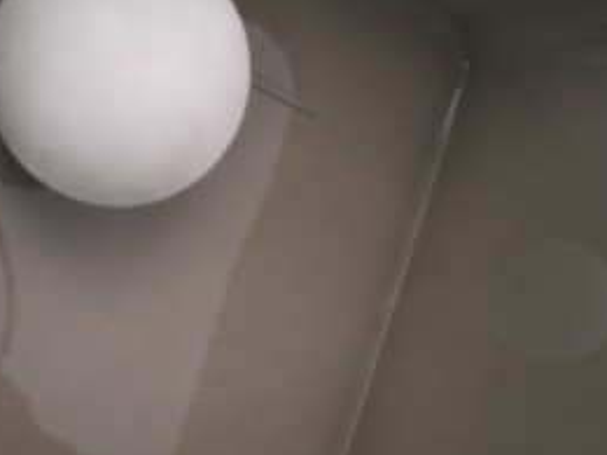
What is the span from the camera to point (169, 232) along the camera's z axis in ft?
0.47

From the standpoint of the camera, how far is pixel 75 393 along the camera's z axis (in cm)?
13.3

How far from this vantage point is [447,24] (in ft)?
0.61

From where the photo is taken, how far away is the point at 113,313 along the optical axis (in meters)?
0.14

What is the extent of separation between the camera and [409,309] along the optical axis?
18.3 cm

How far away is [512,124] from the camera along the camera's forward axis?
182mm

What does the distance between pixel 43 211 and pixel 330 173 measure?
68mm

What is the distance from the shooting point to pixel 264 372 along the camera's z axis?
16.3 cm

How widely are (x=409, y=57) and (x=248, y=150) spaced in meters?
0.05

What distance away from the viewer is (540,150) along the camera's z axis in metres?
0.18

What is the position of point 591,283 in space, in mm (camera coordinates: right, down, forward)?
(57, 12, 163)

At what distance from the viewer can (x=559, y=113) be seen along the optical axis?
0.579 ft

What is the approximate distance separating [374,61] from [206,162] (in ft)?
0.25

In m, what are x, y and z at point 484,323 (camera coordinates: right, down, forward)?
(0.039, 0.022, 0.173)

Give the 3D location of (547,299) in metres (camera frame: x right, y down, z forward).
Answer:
(0.050, 0.016, 0.167)

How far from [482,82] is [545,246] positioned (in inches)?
1.72
